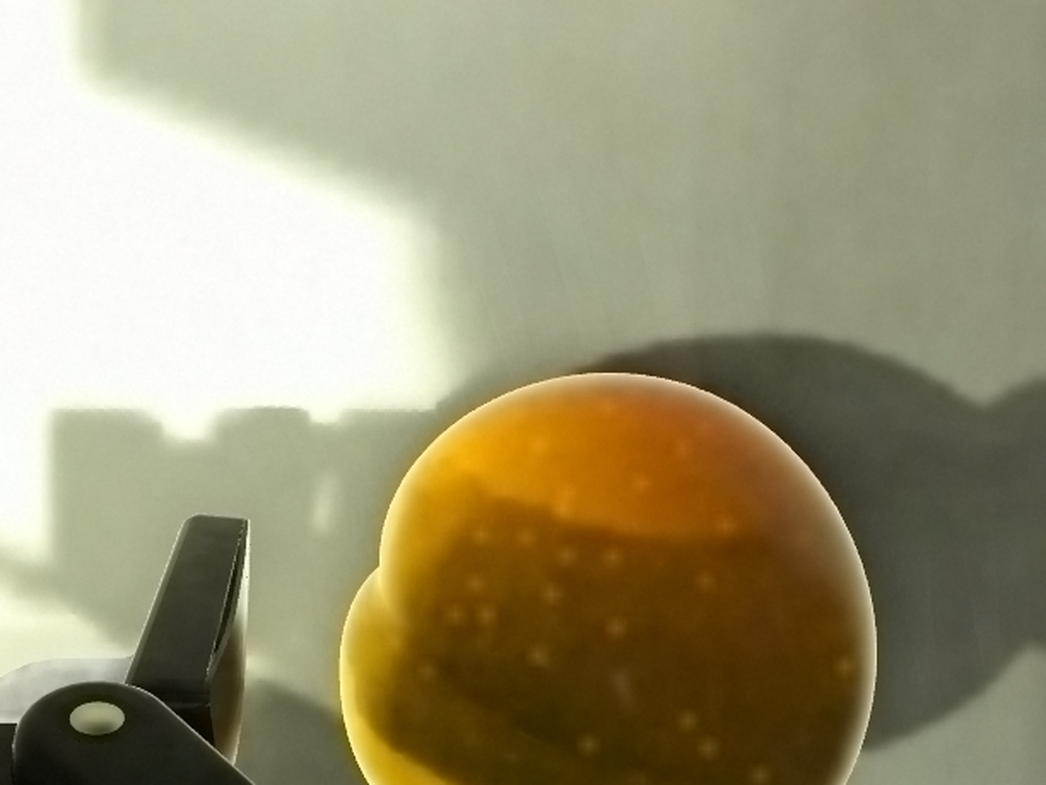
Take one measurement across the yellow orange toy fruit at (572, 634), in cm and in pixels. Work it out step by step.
Physical size ≈ 5.3 cm
Edges: (379, 560), (861, 747)
Apparent size = sqrt((861 - 379)^2 + (747 - 560)^2) = 517 px
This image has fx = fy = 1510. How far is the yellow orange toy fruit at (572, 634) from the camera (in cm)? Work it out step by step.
Depth = focal length * physical size / apparent size = 1510 * 5.3 / 517 = 15.5 cm
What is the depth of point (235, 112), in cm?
18.0
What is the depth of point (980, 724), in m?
0.205
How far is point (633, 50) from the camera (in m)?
0.175
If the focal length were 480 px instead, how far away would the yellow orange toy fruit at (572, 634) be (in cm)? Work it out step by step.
Depth = focal length * physical size / apparent size = 480 * 5.3 / 517 = 4.9 cm
